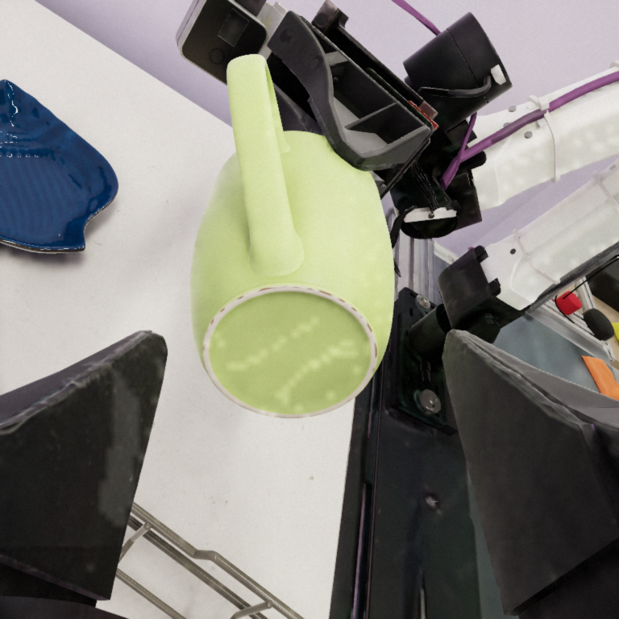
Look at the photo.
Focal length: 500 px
Measure the grey wire dish rack seen at (166, 546) to the green mug seen at (265, 251), straight line.
A) 38cm B) 88cm C) 25cm D) 58cm
C

Compute the depth of point (238, 583) in camera coordinates.
A) 39cm B) 63cm
A

Find the depth of the green mug seen at (265, 251).
A) 14cm B) 10cm
A

What depth would a depth sensor at the camera report for point (137, 612)?
A) 34cm B) 12cm C) 20cm
A

